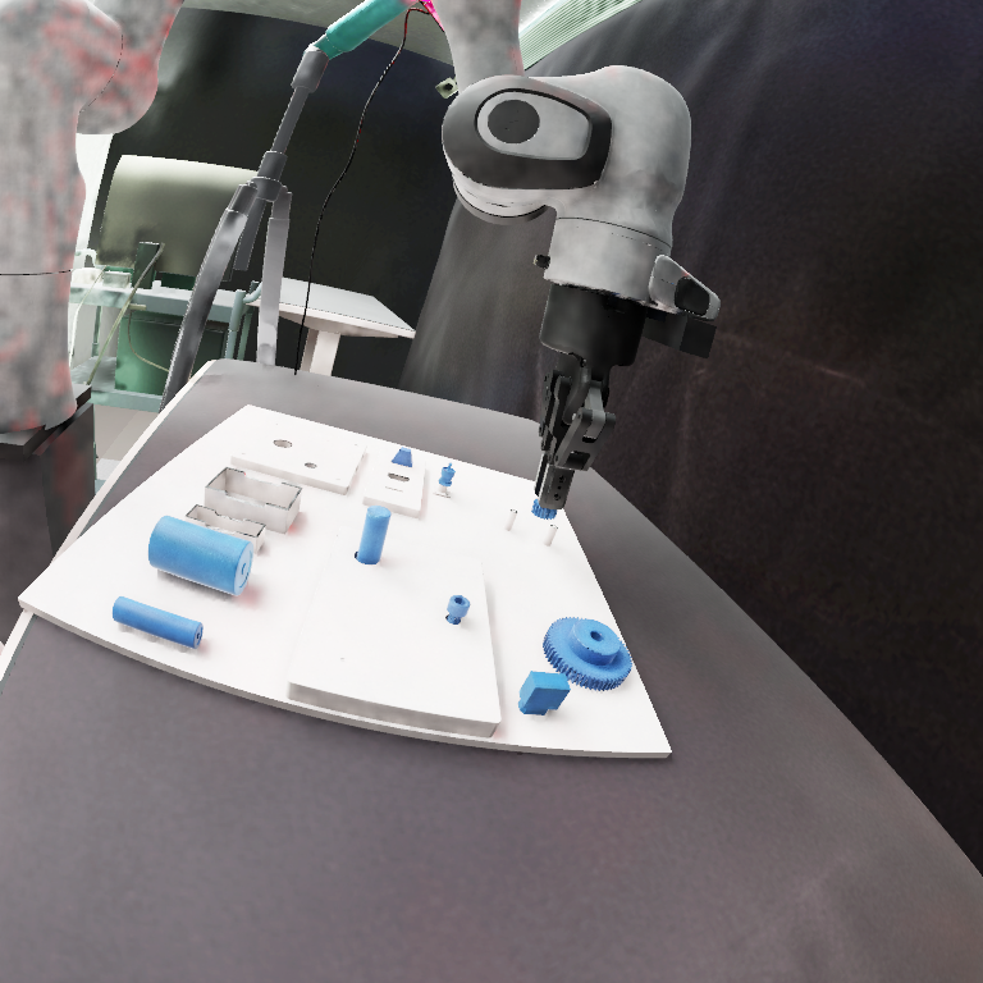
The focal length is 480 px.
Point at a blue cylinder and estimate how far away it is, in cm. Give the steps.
Pixel: (371, 536)
Edges: (366, 564), (380, 505)
Span in pixels = sqrt((380 - 366)^2 + (564 - 505)^2) = 61 px
Actual span ≈ 4.0 cm
Depth = focal length * actual span / span in pixels = 480 * 4.0 / 61 = 31.5 cm
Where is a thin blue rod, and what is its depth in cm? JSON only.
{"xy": [163, 620], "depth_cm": 19.3}
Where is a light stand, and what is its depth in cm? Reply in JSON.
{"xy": [222, 250], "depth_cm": 50.3}
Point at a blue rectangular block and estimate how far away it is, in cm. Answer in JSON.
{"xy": [539, 684], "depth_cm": 23.4}
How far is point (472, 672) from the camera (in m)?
0.243
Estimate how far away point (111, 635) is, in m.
0.182
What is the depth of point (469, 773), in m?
0.204
